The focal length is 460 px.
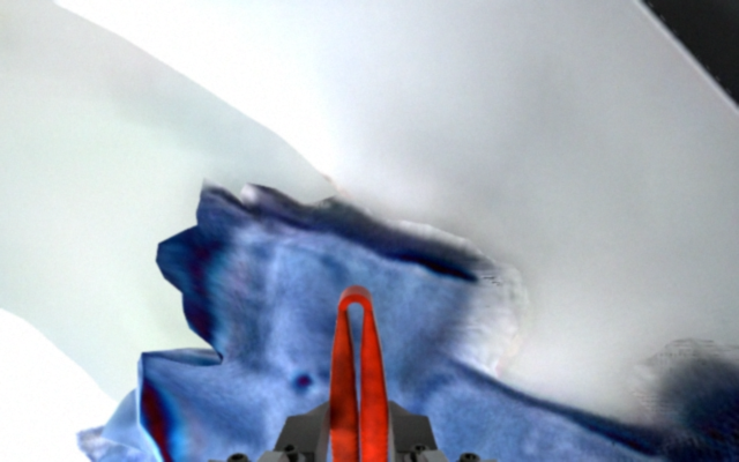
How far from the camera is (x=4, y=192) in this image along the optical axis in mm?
199

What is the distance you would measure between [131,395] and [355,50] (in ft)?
0.515

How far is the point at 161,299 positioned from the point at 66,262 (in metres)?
0.044

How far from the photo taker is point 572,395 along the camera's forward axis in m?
0.254

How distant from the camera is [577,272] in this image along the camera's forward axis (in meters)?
0.226

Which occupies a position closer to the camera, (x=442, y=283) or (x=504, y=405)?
(x=442, y=283)

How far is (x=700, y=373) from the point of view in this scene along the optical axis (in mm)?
183

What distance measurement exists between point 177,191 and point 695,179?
232 millimetres

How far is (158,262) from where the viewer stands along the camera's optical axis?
151 mm

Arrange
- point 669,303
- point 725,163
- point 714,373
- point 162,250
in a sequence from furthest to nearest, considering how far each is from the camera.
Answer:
point 669,303 → point 725,163 → point 714,373 → point 162,250

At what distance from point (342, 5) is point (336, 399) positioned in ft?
0.507

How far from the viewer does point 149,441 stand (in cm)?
16.3

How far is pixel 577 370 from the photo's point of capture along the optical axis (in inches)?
9.75

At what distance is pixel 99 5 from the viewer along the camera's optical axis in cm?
18.3

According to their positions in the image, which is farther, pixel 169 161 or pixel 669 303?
pixel 669 303

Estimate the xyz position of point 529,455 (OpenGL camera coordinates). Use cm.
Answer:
(7.2, -10.1, -20.8)

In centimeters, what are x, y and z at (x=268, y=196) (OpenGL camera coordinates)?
(-4.0, 1.4, -18.4)
